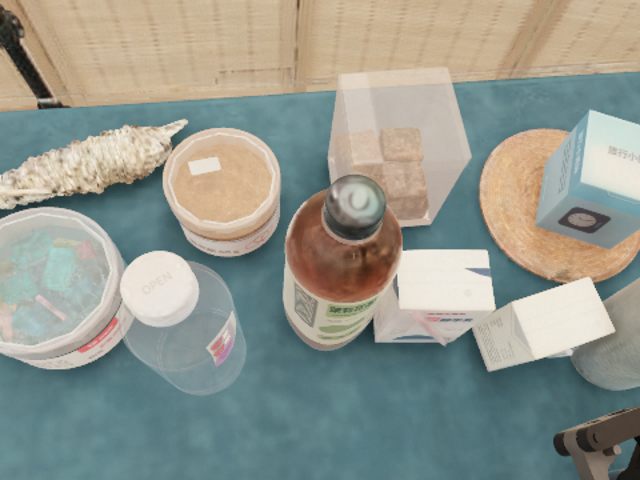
Question: Estimate, in the real 3D scene, the distance from the round woven mat at (519, 166) to the light blue box at (590, 192). Measure in inches. Digits only.
Answer: 3.9

Question: Estimate, in the real 3D scene, the distance from point (594, 8) to point (251, 236). Measure in inches. Digits only.
Answer: 37.4

Question: Estimate, in the real 3D scene, the distance from the brown bottle at (324, 286) to the small white box at (514, 331). Measure in inches. Digits only.
Answer: 6.3

Question: Estimate, in the real 3D scene, the distance from point (604, 350) to point (476, 320). Measure in inches. Digits only.
Answer: 4.1

Question: Estimate, in the real 3D scene, the distance from point (315, 295) to point (83, 82). Measure in inches. Digits only.
Answer: 42.9

Question: For this image, is the brown bottle at (324, 286) less than 8 inches away from the camera? (Y/N)
Answer: N

